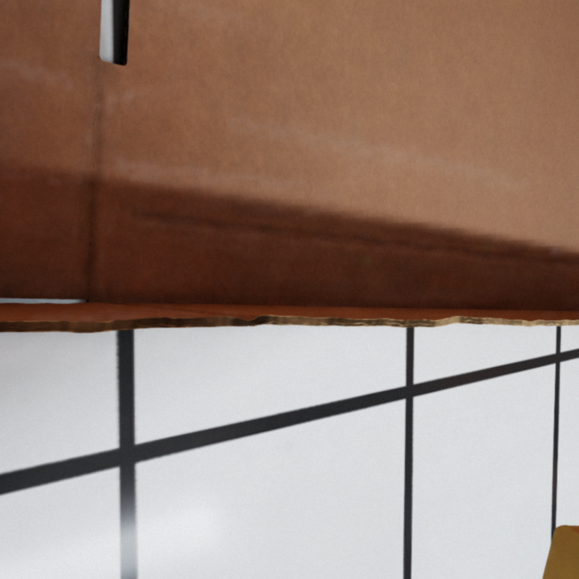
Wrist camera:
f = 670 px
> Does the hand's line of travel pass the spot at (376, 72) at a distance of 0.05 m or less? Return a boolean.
False
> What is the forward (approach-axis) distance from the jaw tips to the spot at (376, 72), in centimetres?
12.6 cm.
